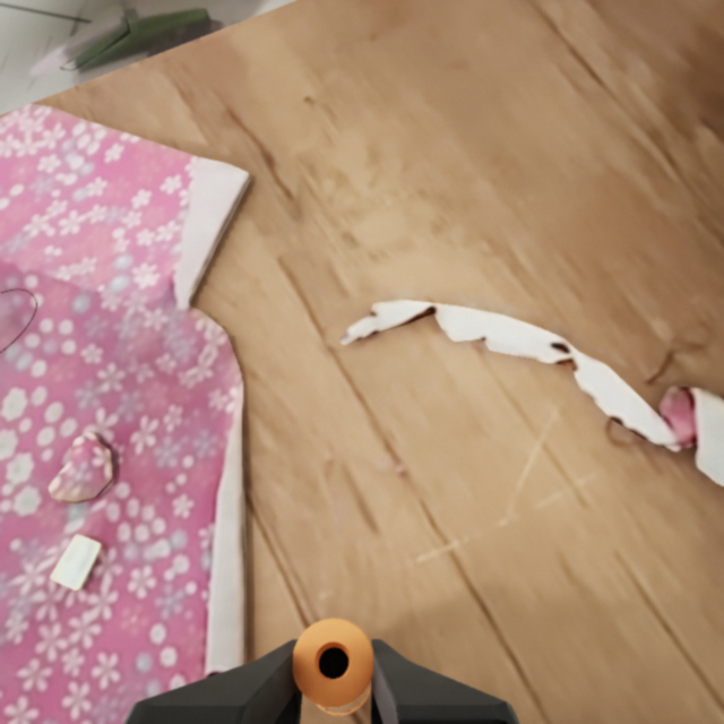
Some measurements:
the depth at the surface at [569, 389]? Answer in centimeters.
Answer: approx. 26.8 cm
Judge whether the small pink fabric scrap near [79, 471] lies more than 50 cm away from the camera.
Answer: no
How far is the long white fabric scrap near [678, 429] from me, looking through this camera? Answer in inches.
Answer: approx. 10.1 in
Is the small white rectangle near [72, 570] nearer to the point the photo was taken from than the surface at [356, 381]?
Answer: yes
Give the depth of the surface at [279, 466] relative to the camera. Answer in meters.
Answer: approx. 0.255 m
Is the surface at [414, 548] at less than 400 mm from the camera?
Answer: yes
